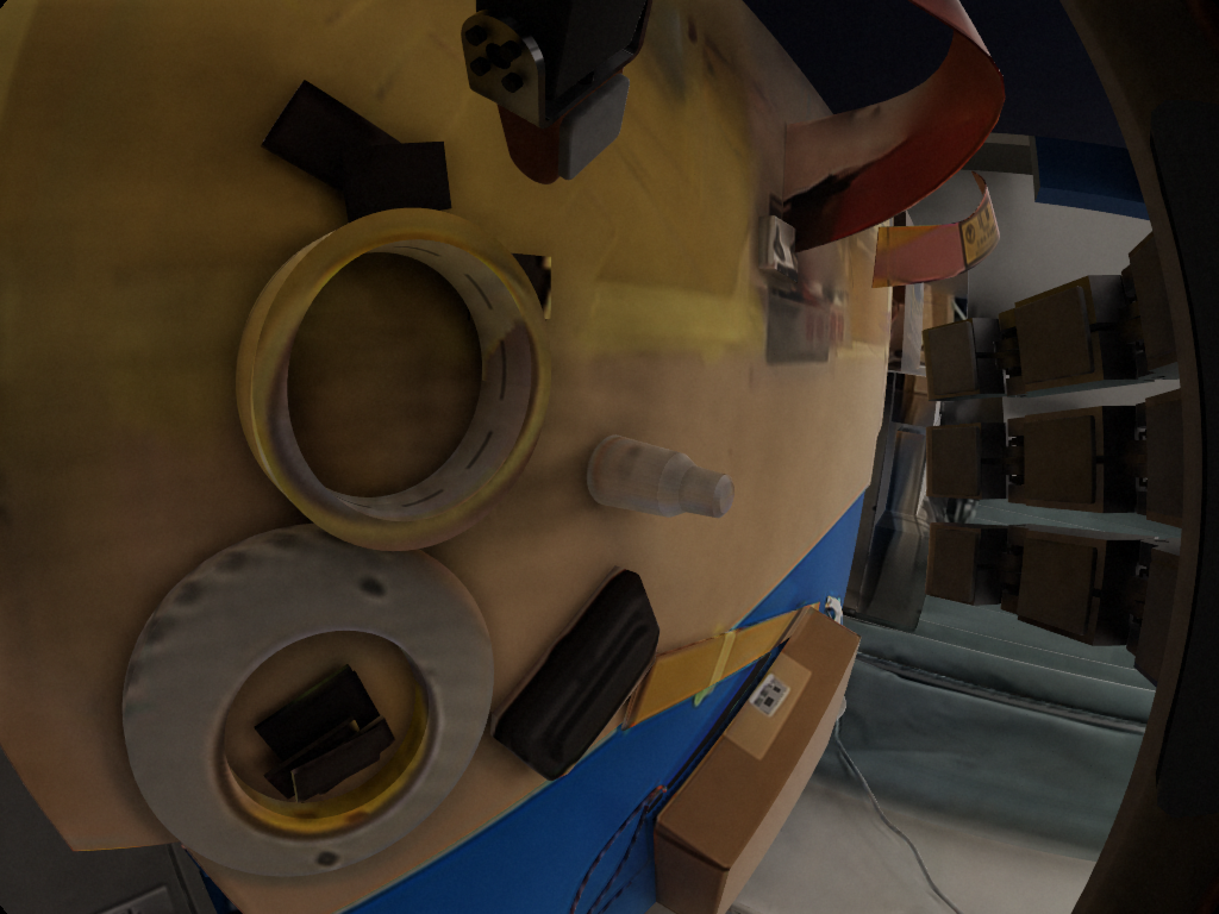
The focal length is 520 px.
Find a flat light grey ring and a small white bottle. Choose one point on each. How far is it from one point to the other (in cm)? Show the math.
Flat light grey ring: at (277, 602), depth ≈ 11.8 cm
Small white bottle: at (614, 471), depth ≈ 21.6 cm
Offset across the image ≈ 9.8 cm
Depth offset = 21.6 - 11.8 = 9.8 cm
Total distance = √(offset across the image² + depth offset²) = √(9.8² + 9.8²) = 13.9 cm
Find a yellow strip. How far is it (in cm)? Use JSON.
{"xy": [725, 655], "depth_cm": 40.3}
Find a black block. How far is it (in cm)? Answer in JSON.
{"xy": [542, 721], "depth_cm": 20.3}
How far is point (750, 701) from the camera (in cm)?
51.2
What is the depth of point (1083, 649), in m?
0.886
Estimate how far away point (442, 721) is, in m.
0.169
